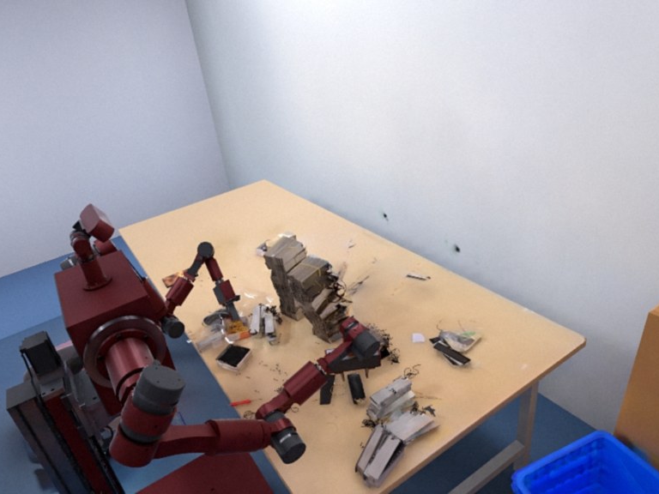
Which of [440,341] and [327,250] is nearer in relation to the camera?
[440,341]

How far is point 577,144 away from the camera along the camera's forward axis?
175.0cm

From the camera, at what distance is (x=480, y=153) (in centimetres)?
212.5

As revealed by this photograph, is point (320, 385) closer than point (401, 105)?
Yes

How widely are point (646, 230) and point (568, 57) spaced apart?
65.1 centimetres

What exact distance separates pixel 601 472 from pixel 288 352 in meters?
0.98

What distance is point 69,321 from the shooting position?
0.97 meters

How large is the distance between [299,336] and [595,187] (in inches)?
48.12

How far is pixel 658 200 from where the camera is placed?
159.8 centimetres

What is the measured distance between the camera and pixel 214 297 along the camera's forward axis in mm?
2096

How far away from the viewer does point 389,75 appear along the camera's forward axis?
7.937ft

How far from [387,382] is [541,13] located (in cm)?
139.0

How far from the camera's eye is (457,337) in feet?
5.44

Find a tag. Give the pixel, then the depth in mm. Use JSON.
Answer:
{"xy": [408, 429], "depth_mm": 1326}

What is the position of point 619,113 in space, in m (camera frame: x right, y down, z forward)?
(0.952, -0.440, 1.597)

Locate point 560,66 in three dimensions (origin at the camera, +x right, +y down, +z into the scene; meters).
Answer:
(0.812, -0.637, 1.693)

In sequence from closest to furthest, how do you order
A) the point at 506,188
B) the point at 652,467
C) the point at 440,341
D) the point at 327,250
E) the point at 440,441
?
1. the point at 652,467
2. the point at 440,441
3. the point at 440,341
4. the point at 506,188
5. the point at 327,250

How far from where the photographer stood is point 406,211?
2.71 metres
